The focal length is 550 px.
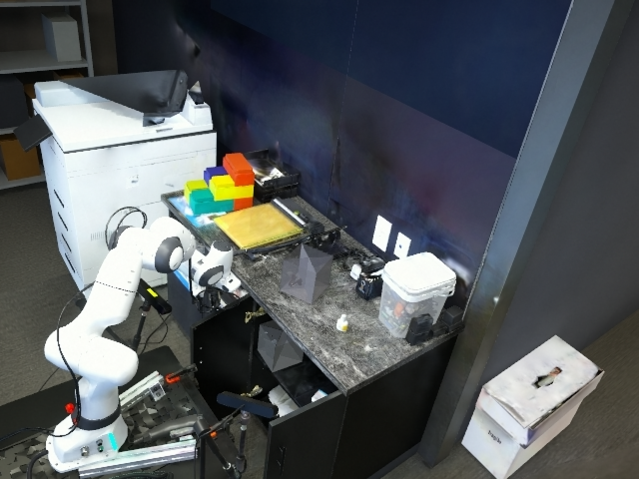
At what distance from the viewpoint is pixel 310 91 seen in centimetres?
259.0

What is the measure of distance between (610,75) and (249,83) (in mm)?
1845

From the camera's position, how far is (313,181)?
2.764m

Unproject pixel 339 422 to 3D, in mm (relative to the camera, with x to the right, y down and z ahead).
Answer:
(74, 663, 1982)

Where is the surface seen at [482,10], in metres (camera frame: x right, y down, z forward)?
(0.528, -0.741, 1.771)

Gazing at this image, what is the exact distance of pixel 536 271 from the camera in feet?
7.298

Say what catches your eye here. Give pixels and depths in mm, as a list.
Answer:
- yellow paper cutter [298, 224]: 2563 mm

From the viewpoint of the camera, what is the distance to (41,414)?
1739 millimetres

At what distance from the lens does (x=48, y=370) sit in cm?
283.6

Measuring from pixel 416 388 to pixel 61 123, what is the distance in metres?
2.175

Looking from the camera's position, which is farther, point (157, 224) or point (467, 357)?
point (467, 357)

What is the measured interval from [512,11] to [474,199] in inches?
25.03

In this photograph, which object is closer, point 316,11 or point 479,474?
point 316,11

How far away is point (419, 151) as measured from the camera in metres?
2.145

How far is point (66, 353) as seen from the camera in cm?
142.0

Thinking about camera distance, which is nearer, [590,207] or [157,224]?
[157,224]

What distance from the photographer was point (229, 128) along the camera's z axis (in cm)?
330.4

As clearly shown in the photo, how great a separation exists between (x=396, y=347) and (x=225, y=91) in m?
1.934
